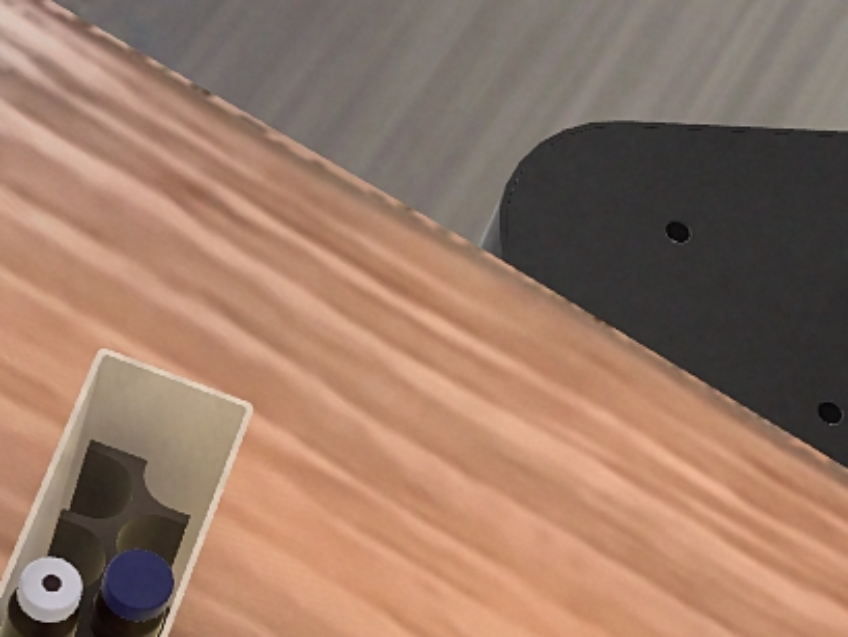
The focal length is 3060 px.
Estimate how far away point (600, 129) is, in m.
1.377
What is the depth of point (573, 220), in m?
1.347
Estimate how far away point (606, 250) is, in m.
1.345
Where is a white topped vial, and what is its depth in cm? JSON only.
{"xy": [36, 625], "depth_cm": 55.4}
